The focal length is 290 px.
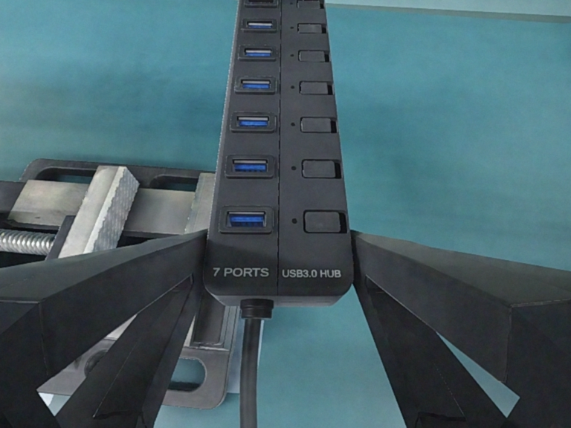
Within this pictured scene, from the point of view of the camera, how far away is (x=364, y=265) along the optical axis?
8.5 centimetres

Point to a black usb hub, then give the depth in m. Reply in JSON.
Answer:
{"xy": [258, 232], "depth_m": 0.090}

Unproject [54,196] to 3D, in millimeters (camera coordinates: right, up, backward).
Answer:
(-163, 12, -202)

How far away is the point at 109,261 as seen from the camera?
52 millimetres

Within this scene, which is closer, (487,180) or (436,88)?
(487,180)

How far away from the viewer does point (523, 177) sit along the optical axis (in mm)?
251

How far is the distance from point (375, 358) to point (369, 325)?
12.6cm

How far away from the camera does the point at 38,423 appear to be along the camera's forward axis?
3.5 centimetres

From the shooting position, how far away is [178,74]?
30.4 cm

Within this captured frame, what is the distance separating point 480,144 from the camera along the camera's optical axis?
0.267 m

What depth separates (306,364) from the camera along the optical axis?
18.6 centimetres

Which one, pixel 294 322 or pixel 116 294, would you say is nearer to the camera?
pixel 116 294

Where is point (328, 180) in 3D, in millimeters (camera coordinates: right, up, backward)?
(15, 12, -101)

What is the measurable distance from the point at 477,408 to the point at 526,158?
0.282m

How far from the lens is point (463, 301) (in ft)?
0.136

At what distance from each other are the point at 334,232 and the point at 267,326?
0.128m

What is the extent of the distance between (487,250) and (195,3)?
0.422m

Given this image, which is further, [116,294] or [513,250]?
[513,250]
